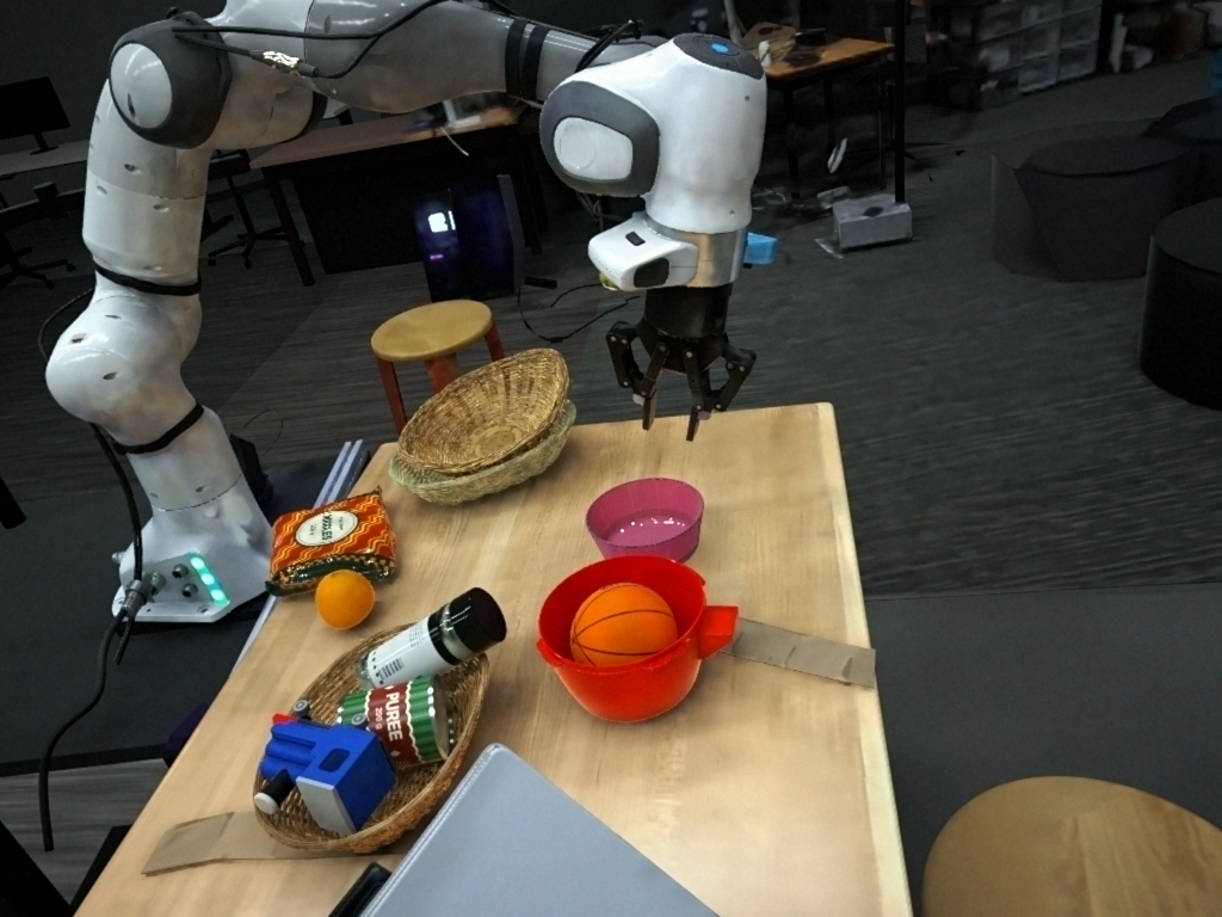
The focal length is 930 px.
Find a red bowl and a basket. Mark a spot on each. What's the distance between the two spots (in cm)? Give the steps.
Red bowl: at (636, 688), depth ≈ 70.7 cm
Basket: at (471, 450), depth ≈ 112.9 cm
Difference in the image plane ≈ 26.3 cm
Depth difference = 112.9 - 70.7 = 42.2 cm
Straight-line distance = sqrt(difference in the image plane^2 + depth difference^2) = sqrt(26.3^2 + 42.2^2) = 49.7 cm
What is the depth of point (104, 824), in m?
2.114
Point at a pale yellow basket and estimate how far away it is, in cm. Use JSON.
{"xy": [487, 480], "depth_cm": 104.8}
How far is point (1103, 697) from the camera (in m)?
1.918
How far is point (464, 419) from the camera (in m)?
1.157
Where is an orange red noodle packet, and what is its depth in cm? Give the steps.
Pixel: (346, 527)
Edge pixels: (269, 564), (392, 529)
Apparent size = sqrt((392 - 269)^2 + (564 - 529)^2) = 128 px
Real size ≈ 13.0 cm
Depth = focal length * real size / apparent size = 930 * 13.0 / 128 = 94.5 cm
